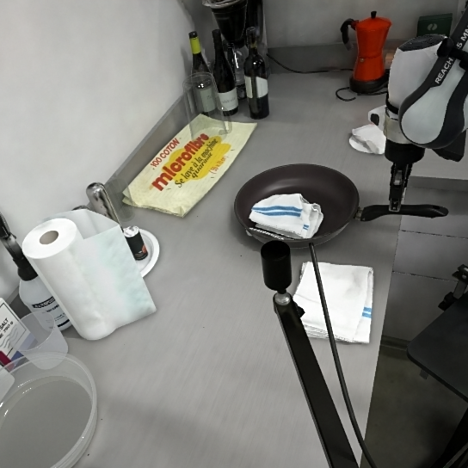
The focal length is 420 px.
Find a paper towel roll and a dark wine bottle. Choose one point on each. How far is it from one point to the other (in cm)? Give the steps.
Paper towel roll: at (72, 269), depth ≈ 84.2 cm
Dark wine bottle: at (254, 68), depth ≈ 140.5 cm
Gap in the image plane ≈ 77.9 cm
Depth gap = 140.5 − 84.2 = 56.3 cm
Total distance = √(gap in the image plane² + depth gap²) = √(77.9² + 56.3²) = 96.1 cm
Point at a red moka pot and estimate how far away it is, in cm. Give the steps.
Location: (372, 49)
Opposite edges: (363, 19), (380, 76)
Span in the image = √((380 − 363)² + (76 − 19)²) = 59 px
Actual span ≈ 19.5 cm
Distance = focal length × actual span ÷ span in the image = 420 × 19.5 ÷ 59 = 138.8 cm
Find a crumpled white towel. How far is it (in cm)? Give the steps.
Location: (297, 209)
Opposite edges: (251, 219), (322, 214)
Span in the image = √((322 − 251)² + (219 − 214)²) = 71 px
Actual span ≈ 18.6 cm
Distance = focal length × actual span ÷ span in the image = 420 × 18.6 ÷ 71 = 110.0 cm
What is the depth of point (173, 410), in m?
0.827
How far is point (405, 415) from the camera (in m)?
1.594
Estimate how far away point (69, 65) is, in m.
1.075
